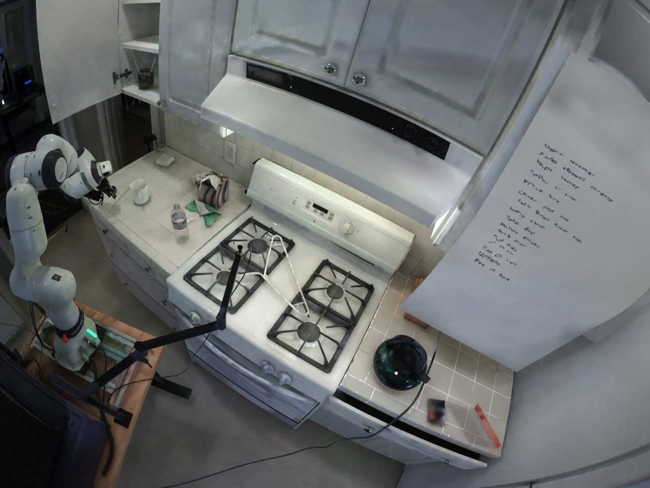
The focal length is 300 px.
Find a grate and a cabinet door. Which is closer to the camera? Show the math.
Grate: pixel (370, 288), depth: about 125.5 cm
Cabinet door: pixel (88, 43), depth: about 75.7 cm
Compare the depths: 75.7 < 125.5
Answer: cabinet door
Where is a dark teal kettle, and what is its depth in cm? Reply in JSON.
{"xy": [410, 360], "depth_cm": 94.0}
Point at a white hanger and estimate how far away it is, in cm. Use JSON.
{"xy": [265, 278], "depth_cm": 112.6}
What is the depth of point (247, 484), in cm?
125.7
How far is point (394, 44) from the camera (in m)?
0.544
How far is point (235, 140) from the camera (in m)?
1.331
